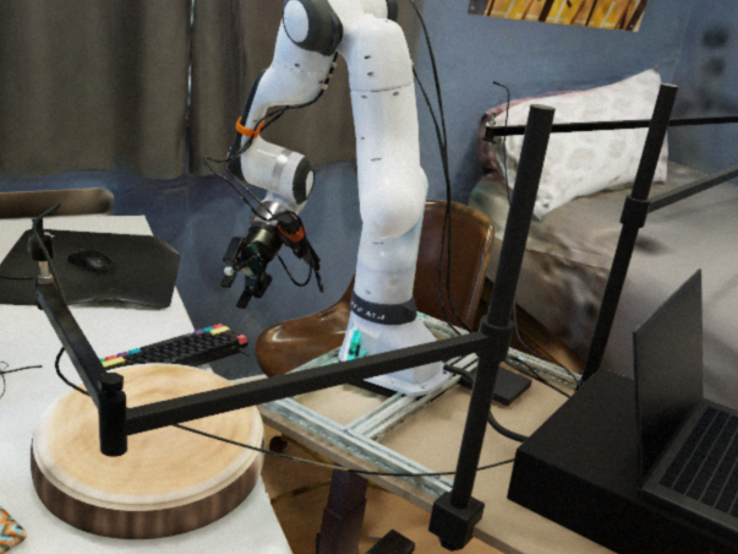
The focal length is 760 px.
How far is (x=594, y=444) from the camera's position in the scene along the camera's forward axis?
1.169 meters

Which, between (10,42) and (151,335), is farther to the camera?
(10,42)

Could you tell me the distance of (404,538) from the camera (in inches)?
79.39

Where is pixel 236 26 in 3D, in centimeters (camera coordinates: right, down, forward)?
(-36.9, -69.9, 212.2)

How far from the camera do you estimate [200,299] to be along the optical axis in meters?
2.513

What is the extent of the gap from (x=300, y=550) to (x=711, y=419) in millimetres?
1229

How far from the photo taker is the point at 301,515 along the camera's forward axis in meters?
2.192

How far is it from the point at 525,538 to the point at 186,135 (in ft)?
5.300

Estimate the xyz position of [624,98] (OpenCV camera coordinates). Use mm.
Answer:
(948, -660, 2810)

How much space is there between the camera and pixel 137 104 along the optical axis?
2.040 meters

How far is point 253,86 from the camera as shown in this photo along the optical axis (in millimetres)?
1476

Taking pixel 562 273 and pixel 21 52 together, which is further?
pixel 562 273

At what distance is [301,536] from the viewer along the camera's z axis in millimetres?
2115

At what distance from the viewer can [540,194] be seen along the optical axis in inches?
101.00

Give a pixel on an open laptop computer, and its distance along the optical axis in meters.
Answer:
[673, 439], 1.163 meters

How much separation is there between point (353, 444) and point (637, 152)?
6.329 ft

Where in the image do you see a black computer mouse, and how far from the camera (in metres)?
(99,261), 1.796 metres

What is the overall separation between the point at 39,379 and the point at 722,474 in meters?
1.144

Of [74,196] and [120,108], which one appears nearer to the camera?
[74,196]
